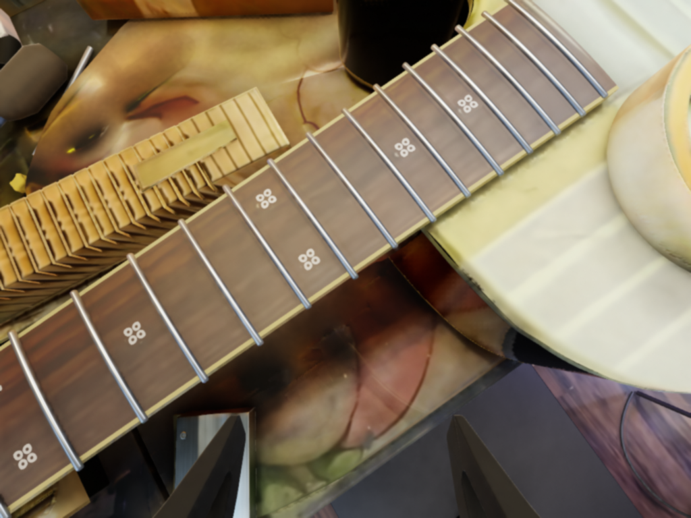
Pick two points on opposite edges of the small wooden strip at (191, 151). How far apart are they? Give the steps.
Real size ≈ 6.4 cm
Opposite edges: (137, 179), (233, 131)
Size in pixels = √((233 - 137)² + (179 - 131)²) = 107 px
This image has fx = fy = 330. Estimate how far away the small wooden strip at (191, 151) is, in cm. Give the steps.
Distance from the camera = focal length · real size / size in pixels = 330 · 6.4 / 107 = 19.7 cm
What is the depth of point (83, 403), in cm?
10.9
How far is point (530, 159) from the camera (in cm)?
13.1
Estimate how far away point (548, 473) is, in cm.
79.4
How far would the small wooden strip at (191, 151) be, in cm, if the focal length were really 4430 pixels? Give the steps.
Distance from the camera = focal length · real size / size in pixels = 4430 · 6.4 / 107 = 265.0 cm
